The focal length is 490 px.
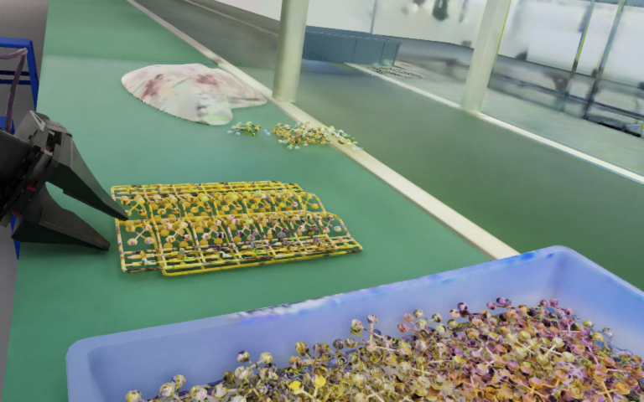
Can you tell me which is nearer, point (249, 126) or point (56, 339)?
point (56, 339)

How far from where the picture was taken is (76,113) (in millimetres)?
896

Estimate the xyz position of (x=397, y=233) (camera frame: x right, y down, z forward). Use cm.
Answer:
(9.6, 4.1, 62.1)

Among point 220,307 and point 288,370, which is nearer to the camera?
point 288,370

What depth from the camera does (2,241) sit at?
1.87m

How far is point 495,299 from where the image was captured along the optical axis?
1.524ft

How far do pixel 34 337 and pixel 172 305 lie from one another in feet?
0.34

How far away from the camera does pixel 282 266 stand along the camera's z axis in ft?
1.67

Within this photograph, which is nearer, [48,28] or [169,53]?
[169,53]

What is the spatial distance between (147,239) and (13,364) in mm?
171

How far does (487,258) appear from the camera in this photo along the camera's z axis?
1.943 feet

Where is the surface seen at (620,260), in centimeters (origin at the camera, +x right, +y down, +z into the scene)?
(39.2, 7.8, 63.7)

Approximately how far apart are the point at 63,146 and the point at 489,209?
22.58 inches

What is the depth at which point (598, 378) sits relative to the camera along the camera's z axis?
14.11 inches

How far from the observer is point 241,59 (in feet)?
5.80

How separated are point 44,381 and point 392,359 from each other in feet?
0.79

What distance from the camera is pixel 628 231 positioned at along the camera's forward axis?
2.408ft
